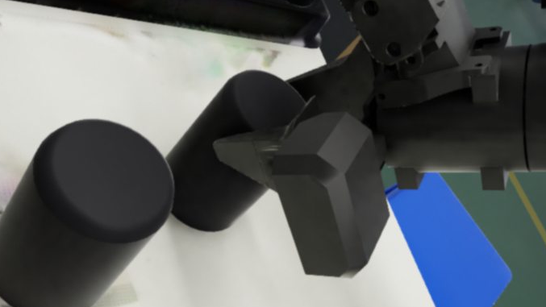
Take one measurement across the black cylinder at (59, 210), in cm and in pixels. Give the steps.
Physical size ≈ 5.6 cm
Edge pixels: (16, 187), (138, 253)
Apparent size = √((138 - 16)² + (253 - 187)²) = 139 px
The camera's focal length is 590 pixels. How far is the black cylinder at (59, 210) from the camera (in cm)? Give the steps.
Depth = focal length · physical size / apparent size = 590 · 5.6 / 139 = 23.8 cm
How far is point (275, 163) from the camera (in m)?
0.223
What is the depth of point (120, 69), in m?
0.394
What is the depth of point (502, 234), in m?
2.030
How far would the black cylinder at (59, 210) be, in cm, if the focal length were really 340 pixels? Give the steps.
Depth = focal length · physical size / apparent size = 340 · 5.6 / 139 = 13.7 cm
